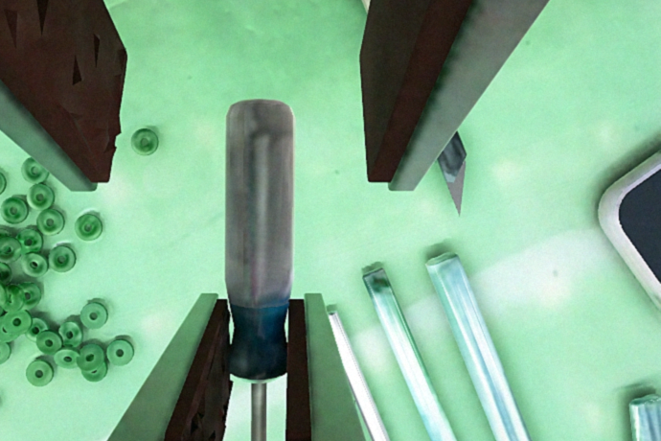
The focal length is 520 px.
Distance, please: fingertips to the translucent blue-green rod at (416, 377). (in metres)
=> Distance is 0.111 m.
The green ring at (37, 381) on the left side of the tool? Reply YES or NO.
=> YES.
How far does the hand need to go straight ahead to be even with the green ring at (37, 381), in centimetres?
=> 8.4 cm more.
